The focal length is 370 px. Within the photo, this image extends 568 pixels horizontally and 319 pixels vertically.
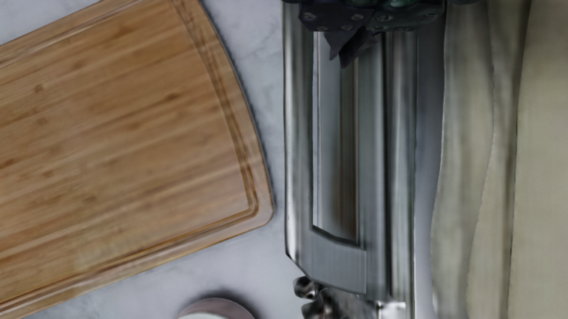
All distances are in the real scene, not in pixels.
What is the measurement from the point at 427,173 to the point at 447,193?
1.5cm

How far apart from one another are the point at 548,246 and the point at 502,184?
37 millimetres

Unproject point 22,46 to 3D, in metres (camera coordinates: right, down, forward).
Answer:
(-0.297, -0.129, 0.425)

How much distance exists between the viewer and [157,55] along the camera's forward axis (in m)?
0.41

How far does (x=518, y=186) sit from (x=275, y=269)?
28.2 centimetres

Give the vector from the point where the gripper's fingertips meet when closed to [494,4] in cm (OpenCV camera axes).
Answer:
(8.4, -2.2, 0.3)

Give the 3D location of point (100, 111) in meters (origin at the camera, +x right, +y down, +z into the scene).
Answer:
(-0.205, -0.053, 0.415)

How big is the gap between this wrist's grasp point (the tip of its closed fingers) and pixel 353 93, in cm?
5.9

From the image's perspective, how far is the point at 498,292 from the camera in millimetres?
195

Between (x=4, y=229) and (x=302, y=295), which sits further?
(x=4, y=229)

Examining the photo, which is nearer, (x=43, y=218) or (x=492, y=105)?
(x=492, y=105)

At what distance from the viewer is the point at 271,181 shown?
1.373 feet

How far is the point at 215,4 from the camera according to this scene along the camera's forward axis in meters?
0.43

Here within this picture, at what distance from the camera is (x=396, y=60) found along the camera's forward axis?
208 millimetres

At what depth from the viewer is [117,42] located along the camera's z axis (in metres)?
0.41

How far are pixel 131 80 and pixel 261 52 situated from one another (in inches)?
5.81

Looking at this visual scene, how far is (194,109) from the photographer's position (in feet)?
1.33

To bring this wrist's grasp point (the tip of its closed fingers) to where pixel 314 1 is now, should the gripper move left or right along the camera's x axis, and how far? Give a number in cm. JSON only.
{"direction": "left", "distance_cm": 1.8}

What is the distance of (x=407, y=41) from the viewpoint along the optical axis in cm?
20.7

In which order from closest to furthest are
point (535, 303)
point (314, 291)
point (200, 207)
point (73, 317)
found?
point (535, 303), point (314, 291), point (200, 207), point (73, 317)

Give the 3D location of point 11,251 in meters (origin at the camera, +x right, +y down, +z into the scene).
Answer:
(-0.308, 0.104, 0.422)

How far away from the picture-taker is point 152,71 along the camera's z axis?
411mm

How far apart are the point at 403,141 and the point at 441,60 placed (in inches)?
1.93

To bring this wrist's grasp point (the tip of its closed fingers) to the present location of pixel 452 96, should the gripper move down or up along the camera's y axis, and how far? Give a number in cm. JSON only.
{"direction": "down", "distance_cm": 2.6}

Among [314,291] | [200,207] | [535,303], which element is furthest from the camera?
[200,207]

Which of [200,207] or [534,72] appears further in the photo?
[200,207]

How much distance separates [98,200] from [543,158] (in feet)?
1.34
